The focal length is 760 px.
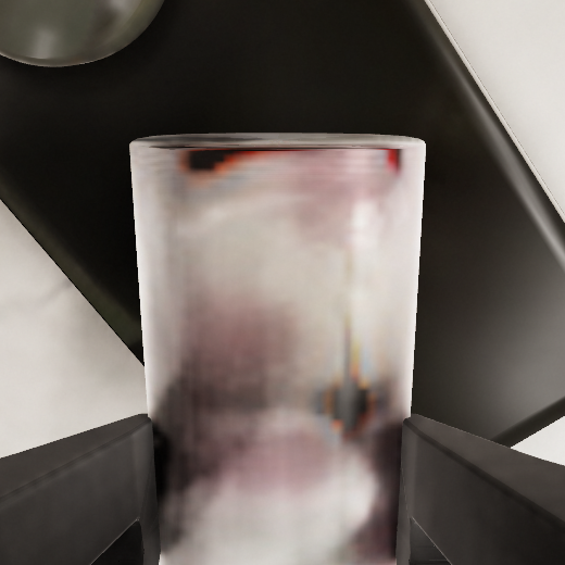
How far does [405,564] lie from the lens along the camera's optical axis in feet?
0.28

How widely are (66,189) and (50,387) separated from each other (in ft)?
0.14

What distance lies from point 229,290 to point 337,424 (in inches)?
0.77

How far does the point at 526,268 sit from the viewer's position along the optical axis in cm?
12.7

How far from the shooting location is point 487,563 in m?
0.05

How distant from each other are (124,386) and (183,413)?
2.58 inches

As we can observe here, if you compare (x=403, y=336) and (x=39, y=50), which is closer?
(x=403, y=336)

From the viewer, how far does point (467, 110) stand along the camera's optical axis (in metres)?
0.12

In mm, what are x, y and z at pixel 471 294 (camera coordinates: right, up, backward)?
(32, -2, -129)

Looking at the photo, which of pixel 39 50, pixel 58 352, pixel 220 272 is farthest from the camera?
pixel 58 352

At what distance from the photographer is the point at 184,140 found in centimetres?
8.1

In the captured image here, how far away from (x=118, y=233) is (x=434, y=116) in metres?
0.06

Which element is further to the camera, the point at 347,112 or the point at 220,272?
the point at 347,112

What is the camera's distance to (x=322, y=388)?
8.2 cm

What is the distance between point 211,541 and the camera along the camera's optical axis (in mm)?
89

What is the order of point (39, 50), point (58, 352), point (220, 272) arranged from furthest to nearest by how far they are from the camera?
point (58, 352)
point (39, 50)
point (220, 272)

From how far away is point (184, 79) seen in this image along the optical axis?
119 millimetres

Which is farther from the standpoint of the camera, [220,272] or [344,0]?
[344,0]

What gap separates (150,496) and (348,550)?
0.079 ft

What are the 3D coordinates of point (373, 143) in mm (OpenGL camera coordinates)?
(9, 14, -79)

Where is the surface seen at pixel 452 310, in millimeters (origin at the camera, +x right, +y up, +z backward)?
(29, -5, -130)

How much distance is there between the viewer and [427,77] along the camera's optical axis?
0.12 metres

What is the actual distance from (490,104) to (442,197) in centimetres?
1.6
